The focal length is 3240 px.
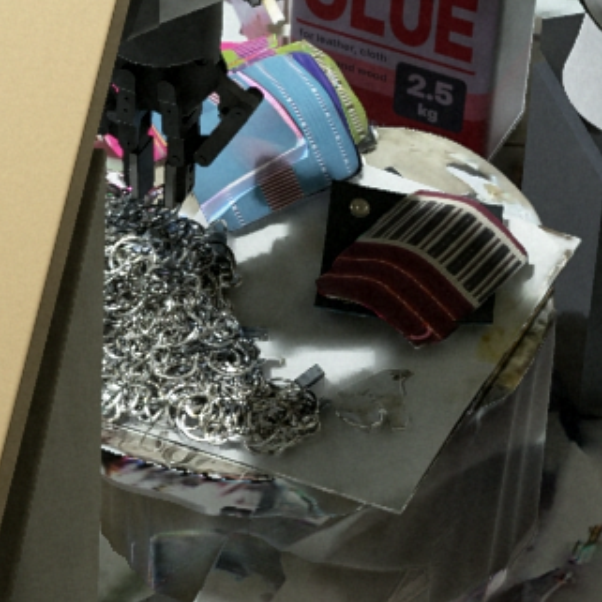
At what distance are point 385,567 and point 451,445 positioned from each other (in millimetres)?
110

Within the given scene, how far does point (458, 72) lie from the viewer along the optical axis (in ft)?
8.10

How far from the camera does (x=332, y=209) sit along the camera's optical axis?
84.22 inches

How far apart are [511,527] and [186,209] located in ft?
1.00

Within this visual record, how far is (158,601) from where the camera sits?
7.152ft

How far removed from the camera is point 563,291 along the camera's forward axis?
7.620 feet

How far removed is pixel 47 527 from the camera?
3.878 ft

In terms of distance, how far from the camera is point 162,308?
2.05 m

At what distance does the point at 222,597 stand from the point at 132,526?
0.13 m

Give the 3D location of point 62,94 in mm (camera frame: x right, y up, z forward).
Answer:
(-91, 79, 1238)

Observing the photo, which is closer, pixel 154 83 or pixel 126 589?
pixel 154 83

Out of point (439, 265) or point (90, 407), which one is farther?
point (439, 265)

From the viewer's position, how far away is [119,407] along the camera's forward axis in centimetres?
200.1

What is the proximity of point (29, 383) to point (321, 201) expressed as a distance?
3.402ft

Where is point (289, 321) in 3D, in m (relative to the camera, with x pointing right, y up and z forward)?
(-0.007, -0.013, 2.079)

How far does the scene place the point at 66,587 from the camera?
1279mm

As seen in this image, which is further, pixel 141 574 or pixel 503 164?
pixel 503 164

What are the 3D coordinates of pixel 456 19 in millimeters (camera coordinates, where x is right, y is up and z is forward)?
(117, 211, 2437)

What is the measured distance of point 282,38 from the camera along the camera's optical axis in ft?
8.68

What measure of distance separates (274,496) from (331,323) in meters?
0.14

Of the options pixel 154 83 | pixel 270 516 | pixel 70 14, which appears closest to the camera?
pixel 70 14

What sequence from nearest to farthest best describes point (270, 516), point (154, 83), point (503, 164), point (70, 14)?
point (70, 14) < point (154, 83) < point (270, 516) < point (503, 164)

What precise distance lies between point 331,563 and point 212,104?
32.1cm
